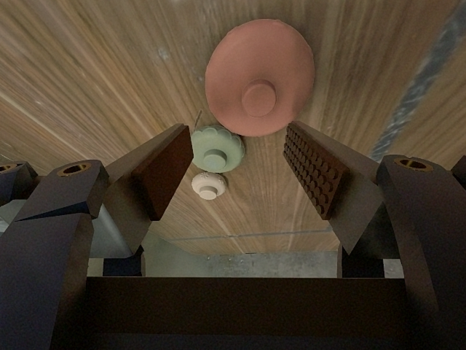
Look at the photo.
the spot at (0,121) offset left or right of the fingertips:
25.2cm left
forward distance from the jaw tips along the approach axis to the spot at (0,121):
7.3cm
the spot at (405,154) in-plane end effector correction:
21.0cm right, 4.9cm down
